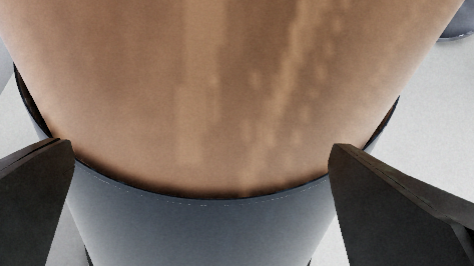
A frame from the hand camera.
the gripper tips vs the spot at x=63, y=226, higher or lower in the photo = higher
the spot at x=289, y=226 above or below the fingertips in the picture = below
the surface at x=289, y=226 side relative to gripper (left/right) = right
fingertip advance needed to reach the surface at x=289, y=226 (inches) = 0.6
